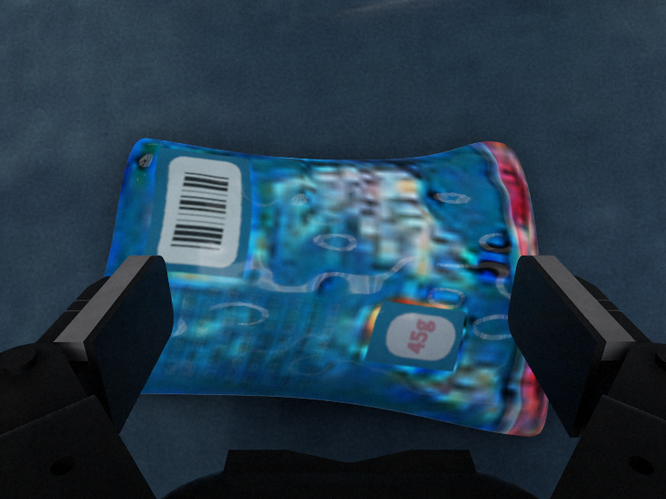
The point at (259, 162) is located ten centimetres from the end effector's fingertips.
In the left-right direction, the point at (438, 151) is displaced from the claw by five centimetres right.
The gap between the jaw tips and the point at (649, 161) is about eighteen centimetres.
